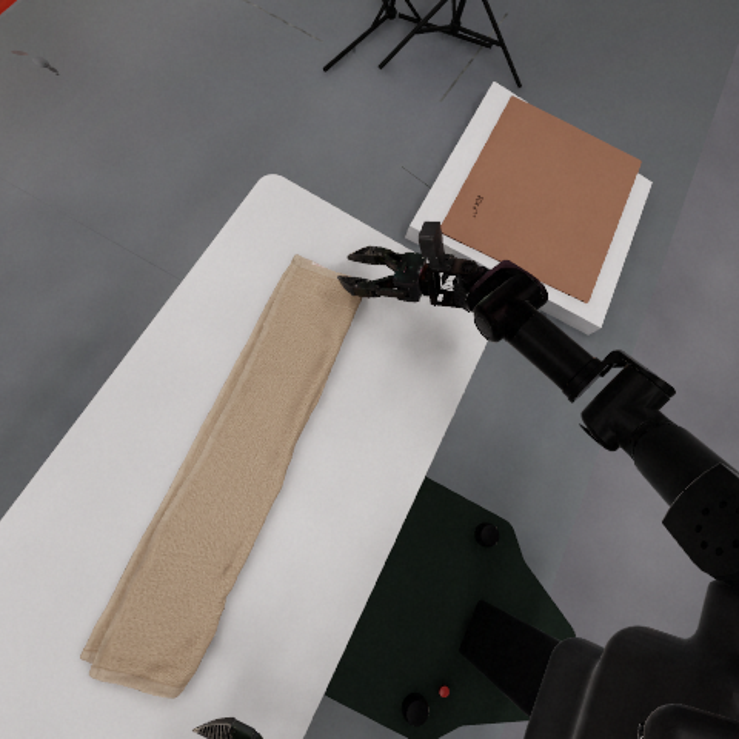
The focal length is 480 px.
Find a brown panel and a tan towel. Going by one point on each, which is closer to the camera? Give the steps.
Brown panel: pixel (561, 171), depth ≈ 209.1 cm
Tan towel: pixel (240, 428), depth ≈ 88.0 cm
Depths: 88.0 < 209.1
Closer: tan towel
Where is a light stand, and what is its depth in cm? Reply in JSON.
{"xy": [417, 30], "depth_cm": 207.8}
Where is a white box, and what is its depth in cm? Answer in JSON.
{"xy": [605, 285], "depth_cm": 199.1}
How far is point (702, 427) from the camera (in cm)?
201.7
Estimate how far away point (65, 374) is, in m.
1.583
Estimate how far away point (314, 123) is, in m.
2.029
